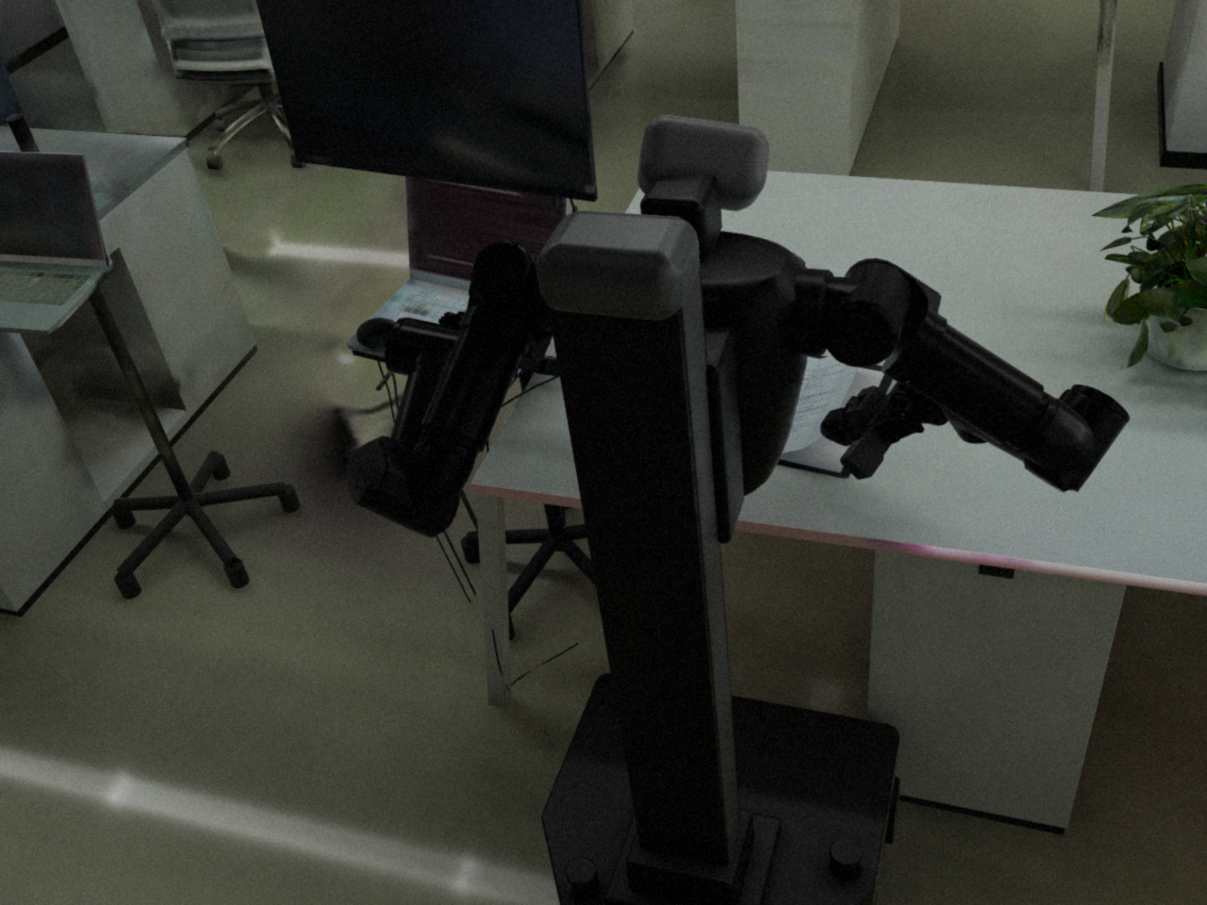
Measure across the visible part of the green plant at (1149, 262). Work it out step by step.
Actual span ≈ 29.1 cm
Edges: (1149, 191), (1149, 352)
Span in the image = 352 - 191 = 161 px
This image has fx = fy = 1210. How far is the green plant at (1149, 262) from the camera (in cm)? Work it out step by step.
Depth = focal length × actual span / span in the image = 1210 × 29.1 / 161 = 218.7 cm
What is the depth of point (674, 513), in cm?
140.7
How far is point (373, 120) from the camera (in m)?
2.106
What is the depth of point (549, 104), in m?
1.950
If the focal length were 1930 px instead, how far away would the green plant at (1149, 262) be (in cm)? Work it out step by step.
Depth = focal length × actual span / span in the image = 1930 × 29.1 / 161 = 348.8 cm
